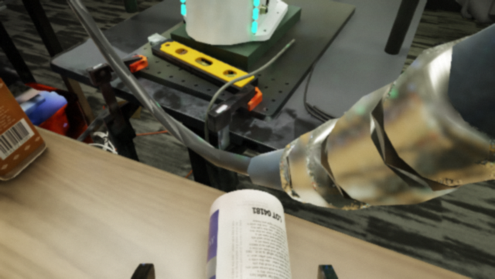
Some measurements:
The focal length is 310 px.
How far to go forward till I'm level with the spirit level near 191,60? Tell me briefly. Around 384 mm forward.
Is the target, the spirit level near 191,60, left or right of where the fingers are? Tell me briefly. Easy: left.
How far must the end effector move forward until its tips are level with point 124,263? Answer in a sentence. Point 124,263 is 21 mm ahead.
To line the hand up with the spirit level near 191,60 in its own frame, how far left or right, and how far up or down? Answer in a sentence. Move the gripper 89 mm left and 130 mm up.
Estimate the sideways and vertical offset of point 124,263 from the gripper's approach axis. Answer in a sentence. The sideways and vertical offset from the gripper's axis to point 124,263 is 72 mm left and 13 mm down.
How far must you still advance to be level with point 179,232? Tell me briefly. 38 mm ahead.
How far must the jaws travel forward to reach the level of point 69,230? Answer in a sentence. It's 40 mm.
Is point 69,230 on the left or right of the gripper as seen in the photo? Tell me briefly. Left, that's it.
